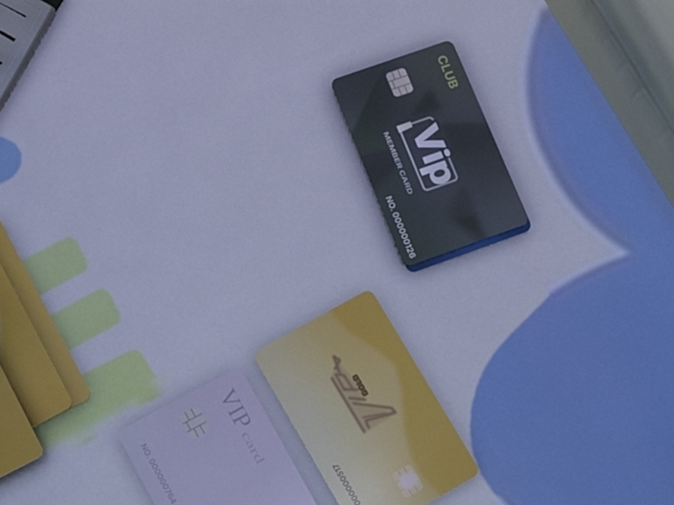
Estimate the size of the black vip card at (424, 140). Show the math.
Actual size ≈ 8.6 cm
Edge pixels: (392, 59), (467, 245)
Size in pixels = √((467 − 392)² + (245 − 59)²) = 201 px
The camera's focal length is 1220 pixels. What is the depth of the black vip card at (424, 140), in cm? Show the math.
Distance from the camera = focal length × actual size ÷ size in pixels = 1220 × 8.6 ÷ 201 = 52.2 cm
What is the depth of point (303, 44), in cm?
51.3
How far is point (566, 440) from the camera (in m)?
0.482
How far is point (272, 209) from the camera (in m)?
0.498
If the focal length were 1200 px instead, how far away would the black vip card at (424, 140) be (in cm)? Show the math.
Distance from the camera = focal length × actual size ÷ size in pixels = 1200 × 8.6 ÷ 201 = 51.3 cm
